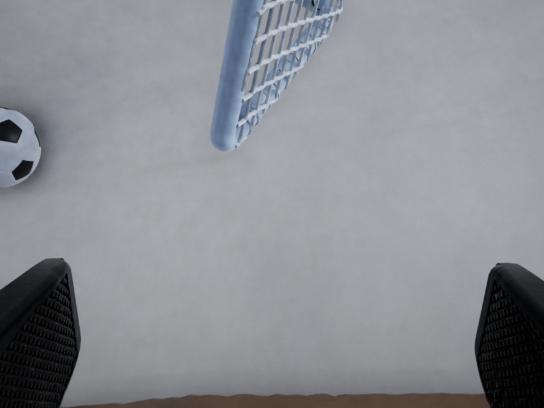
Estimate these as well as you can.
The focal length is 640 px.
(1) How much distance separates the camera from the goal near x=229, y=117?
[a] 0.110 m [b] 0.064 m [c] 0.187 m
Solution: [c] 0.187 m
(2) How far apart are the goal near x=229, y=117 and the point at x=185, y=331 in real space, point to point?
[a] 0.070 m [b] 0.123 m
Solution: [b] 0.123 m
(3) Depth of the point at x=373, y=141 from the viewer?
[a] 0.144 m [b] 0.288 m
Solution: [b] 0.288 m
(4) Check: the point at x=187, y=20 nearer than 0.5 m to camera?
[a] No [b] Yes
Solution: [b] Yes
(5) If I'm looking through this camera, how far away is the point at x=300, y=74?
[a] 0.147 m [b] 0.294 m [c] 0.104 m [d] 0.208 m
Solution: [b] 0.294 m
